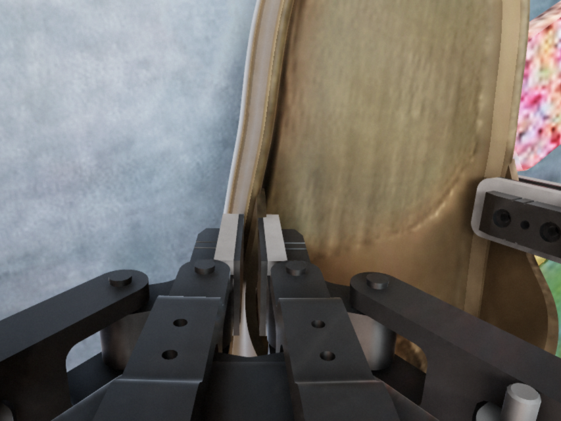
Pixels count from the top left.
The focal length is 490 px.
How far is the spot at (x=552, y=306) from where the picture was taken? (in cm)
Answer:
About 15.5 centimetres from the camera.
In this picture, how far from the camera is the spot at (x=175, y=252)? (in cm)
Answer:
It's roughly 21.8 centimetres from the lens.
The spot at (x=122, y=58) closer than the spot at (x=550, y=281)?
Answer:
Yes
